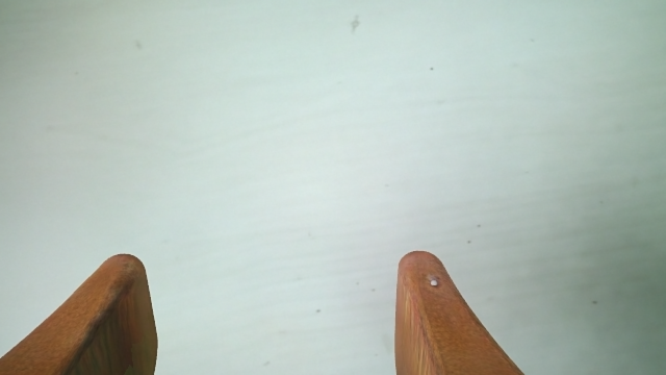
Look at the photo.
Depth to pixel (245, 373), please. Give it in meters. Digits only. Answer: 0.274
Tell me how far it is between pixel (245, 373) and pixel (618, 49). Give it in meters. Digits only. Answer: 0.211
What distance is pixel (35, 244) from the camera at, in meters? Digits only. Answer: 0.279
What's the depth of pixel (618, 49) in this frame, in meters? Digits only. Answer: 0.292
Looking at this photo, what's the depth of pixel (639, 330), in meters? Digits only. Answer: 0.278
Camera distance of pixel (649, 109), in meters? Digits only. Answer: 0.289
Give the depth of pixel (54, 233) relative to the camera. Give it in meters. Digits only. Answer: 0.280
